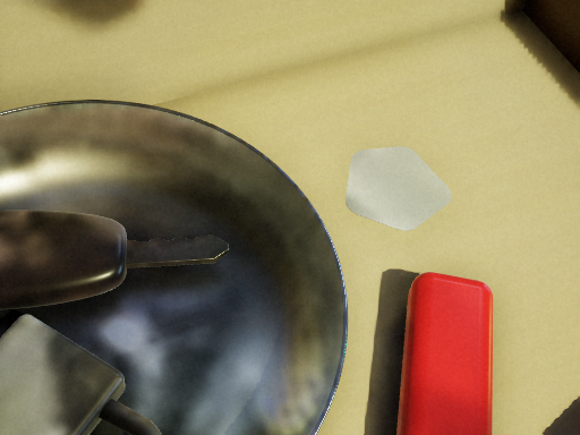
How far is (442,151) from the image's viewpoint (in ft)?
0.850

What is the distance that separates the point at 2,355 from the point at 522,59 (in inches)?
7.95

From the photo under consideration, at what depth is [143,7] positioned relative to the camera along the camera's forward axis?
0.228 metres

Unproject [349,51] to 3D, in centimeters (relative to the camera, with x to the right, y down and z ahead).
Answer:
(2.1, -5.8, 28.1)

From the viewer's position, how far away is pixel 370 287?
226mm

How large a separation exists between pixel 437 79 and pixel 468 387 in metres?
0.123

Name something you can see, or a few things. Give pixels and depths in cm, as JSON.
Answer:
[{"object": "red rounded box", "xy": [449, 401], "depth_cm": 19.1}, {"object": "car key", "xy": [53, 271], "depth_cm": 20.3}]

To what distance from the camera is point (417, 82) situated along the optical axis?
0.277 m

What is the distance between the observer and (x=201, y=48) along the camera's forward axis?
0.818ft

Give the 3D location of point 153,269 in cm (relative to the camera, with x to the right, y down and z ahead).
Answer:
(-3.7, 1.4, 22.0)

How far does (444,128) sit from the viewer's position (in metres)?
0.265

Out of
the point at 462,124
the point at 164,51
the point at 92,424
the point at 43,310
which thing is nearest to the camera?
the point at 92,424

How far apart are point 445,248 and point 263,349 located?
0.065 meters

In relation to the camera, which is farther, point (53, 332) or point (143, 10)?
point (143, 10)

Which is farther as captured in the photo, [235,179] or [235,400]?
[235,179]

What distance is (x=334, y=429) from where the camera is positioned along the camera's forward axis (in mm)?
200

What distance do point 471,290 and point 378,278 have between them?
0.028 metres

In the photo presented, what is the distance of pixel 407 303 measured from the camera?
224 mm
